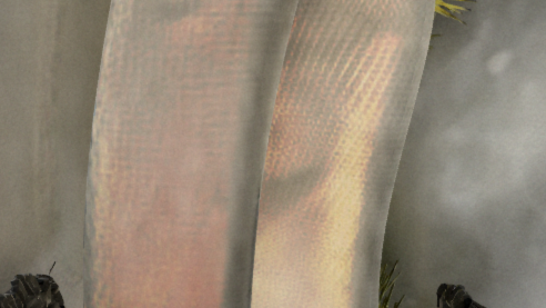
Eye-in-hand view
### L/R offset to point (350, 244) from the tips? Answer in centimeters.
2.0 centimeters right

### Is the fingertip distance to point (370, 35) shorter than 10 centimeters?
yes

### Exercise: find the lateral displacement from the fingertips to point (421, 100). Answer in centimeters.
4.3 centimeters right

